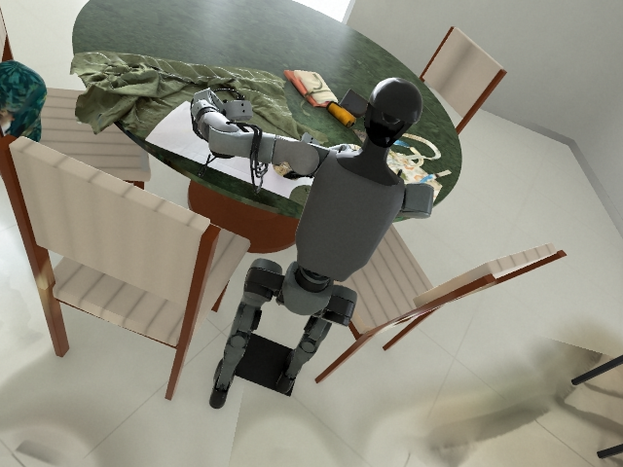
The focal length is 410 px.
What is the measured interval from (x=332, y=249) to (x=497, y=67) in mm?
1670

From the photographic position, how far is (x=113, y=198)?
790 millimetres

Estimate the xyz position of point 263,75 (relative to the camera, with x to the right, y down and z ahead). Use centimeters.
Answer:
(-18.4, -61.0, 160.4)

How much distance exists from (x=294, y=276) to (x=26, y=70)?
3.291 ft

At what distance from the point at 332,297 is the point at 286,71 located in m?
0.980

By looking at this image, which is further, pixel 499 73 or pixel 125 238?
pixel 499 73

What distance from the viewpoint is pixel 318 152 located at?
0.917 metres

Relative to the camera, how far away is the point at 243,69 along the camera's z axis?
1.581m

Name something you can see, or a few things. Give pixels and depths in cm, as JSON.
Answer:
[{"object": "ochre thread spool", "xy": [349, 123], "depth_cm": 153.8}, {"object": "cream folded fabric", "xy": [309, 78], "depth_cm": 163.5}, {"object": "dining chair", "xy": [393, 302], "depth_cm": 154.0}]

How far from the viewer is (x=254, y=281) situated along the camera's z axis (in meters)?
1.132

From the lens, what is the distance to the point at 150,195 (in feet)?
2.617

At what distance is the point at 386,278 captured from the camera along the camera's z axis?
1603 mm

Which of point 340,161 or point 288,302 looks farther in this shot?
point 288,302

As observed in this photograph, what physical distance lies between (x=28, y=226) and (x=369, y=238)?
75.6 cm

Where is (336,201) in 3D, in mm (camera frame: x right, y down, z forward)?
(56, -70, 911)

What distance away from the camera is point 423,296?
1225 mm

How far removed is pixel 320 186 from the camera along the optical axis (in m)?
0.906

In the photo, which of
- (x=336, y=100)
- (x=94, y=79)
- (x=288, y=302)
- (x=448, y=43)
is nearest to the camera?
(x=288, y=302)
